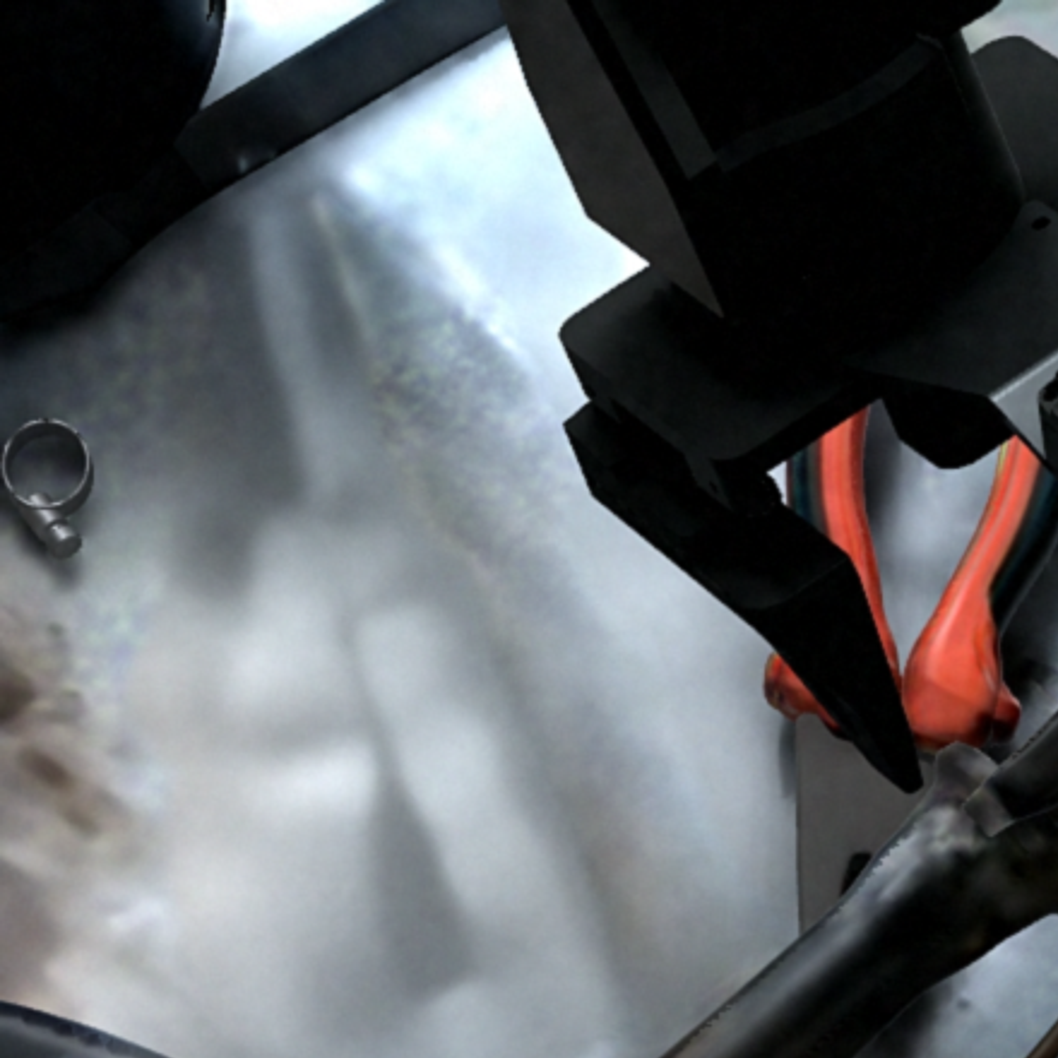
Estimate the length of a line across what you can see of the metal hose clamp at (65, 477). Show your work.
True size ≈ 1.8 cm
Endpoints: (19, 510), (91, 459)
Size in pixels = √((91 - 19)² + (510 - 459)²) = 88 px
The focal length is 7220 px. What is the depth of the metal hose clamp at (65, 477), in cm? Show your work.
Depth = focal length · true size / size in pixels = 7220 · 1.8 / 88 = 147.7 cm
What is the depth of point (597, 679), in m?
1.456
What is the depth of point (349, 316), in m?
1.486
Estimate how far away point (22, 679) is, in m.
1.458
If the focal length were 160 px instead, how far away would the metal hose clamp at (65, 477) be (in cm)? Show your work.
Depth = focal length · true size / size in pixels = 160 · 1.8 / 88 = 3.3 cm
